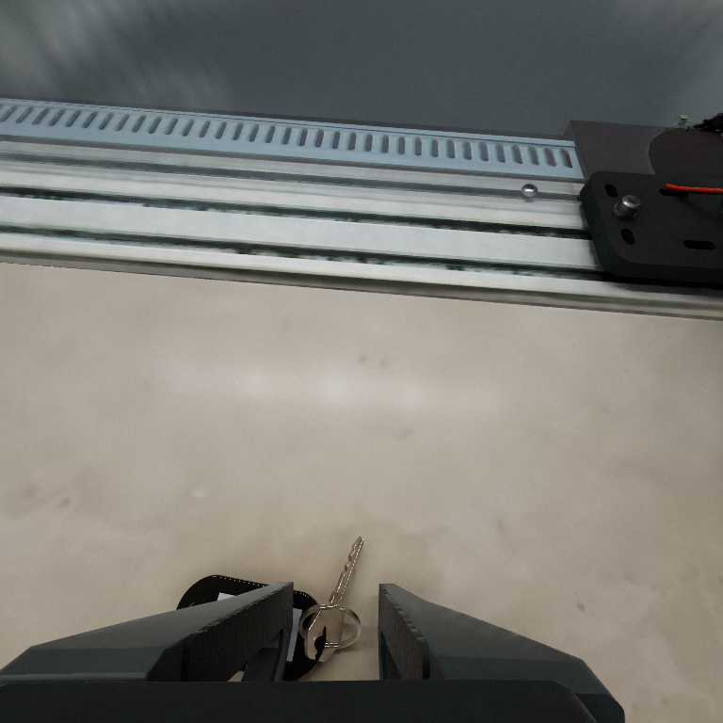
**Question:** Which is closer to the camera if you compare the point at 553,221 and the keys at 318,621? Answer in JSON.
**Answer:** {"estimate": "keys at 318,621"}

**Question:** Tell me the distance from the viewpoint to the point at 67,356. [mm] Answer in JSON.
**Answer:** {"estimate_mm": 151}

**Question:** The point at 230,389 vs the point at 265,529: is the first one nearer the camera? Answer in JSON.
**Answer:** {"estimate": false}

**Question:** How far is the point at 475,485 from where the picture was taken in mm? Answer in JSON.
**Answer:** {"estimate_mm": 131}

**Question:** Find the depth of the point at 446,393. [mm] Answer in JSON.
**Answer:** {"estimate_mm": 148}

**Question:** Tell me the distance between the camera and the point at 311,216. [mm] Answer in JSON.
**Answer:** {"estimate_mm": 200}

